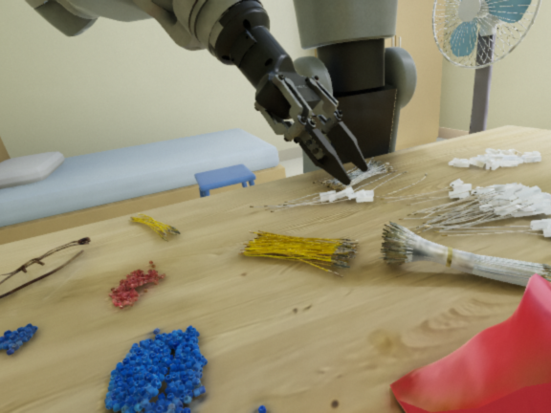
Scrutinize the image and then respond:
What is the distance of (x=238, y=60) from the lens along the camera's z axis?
333 millimetres

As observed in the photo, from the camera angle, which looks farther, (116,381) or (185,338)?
(185,338)

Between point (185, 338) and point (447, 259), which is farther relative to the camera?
point (447, 259)

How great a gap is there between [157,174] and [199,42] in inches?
74.19

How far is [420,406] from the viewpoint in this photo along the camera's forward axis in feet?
0.618

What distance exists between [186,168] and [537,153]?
6.334 feet

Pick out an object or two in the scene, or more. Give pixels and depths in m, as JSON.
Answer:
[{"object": "eyeglasses", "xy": [55, 256], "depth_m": 0.445}, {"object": "standing fan", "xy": [491, 9], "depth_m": 1.152}]

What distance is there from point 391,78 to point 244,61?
502mm

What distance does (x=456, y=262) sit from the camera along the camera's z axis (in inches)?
11.69

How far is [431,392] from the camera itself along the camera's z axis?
189 millimetres

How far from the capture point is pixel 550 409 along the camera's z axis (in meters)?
0.139

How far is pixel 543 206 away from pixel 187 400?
1.466ft

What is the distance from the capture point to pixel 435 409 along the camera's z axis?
0.589 ft

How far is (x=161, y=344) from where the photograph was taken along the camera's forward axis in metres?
0.278

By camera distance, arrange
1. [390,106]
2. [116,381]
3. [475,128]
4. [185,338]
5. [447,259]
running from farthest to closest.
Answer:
[475,128] > [390,106] > [447,259] > [185,338] > [116,381]

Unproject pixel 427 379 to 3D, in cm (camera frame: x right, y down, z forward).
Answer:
(9.6, 10.9, 20.0)

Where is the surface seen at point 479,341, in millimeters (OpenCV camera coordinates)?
(119, 79, 182)

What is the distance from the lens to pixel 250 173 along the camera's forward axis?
178.4 cm
